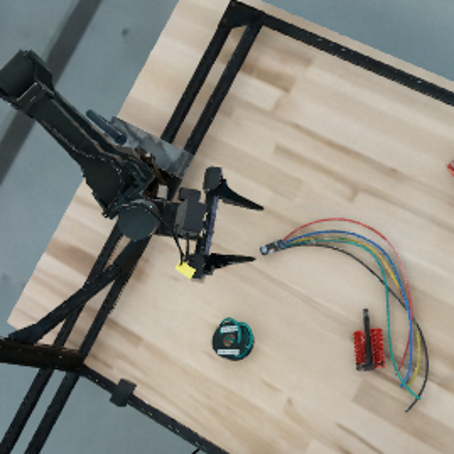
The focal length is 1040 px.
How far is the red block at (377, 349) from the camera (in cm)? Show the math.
Physical size ≈ 6.7 cm
Edges: (375, 329), (379, 367)
Size in pixels = √((379 − 375)² + (367 − 329)²) = 38 px
Distance = focal length × physical size / size in pixels = 1040 × 6.7 / 38 = 183.4 cm
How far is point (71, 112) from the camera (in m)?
1.74
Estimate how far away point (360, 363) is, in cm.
177.8
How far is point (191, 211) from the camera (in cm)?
158.2
